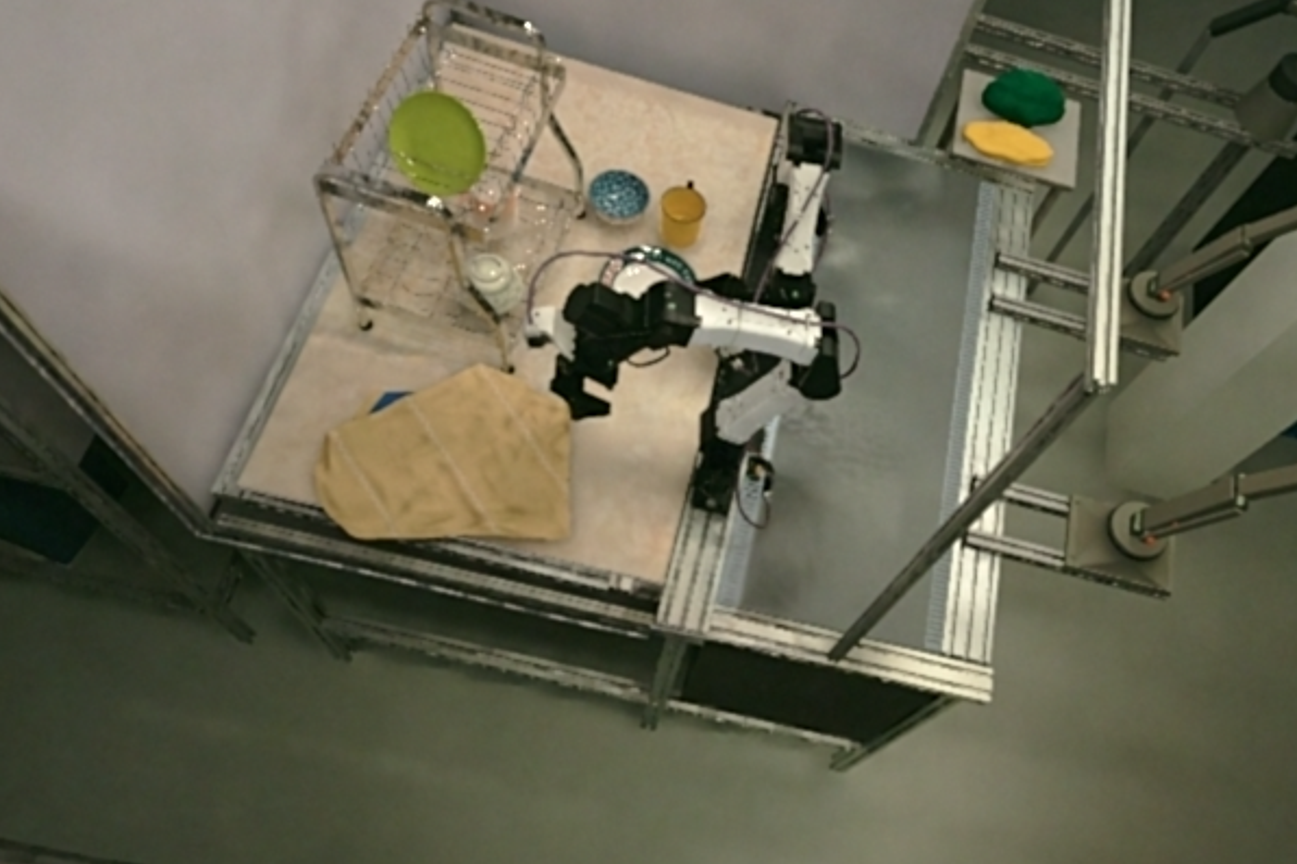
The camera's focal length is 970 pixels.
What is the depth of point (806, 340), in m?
1.34
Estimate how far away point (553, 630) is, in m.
2.51
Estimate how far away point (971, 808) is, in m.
2.53
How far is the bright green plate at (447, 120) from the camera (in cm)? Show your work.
Physical size ≈ 14.9 cm
Opposite edges: (396, 164), (478, 122)
Apparent size = √((478 − 396)² + (164 − 122)²) = 92 px
Depth = focal length × physical size / apparent size = 970 × 14.9 / 92 = 157.1 cm
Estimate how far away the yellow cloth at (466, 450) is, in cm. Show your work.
Physical size ≈ 40.7 cm
Opposite edges: (320, 449), (569, 452)
Apparent size = √((569 − 320)² + (452 − 449)²) = 249 px
Depth = focal length × physical size / apparent size = 970 × 40.7 / 249 = 158.6 cm
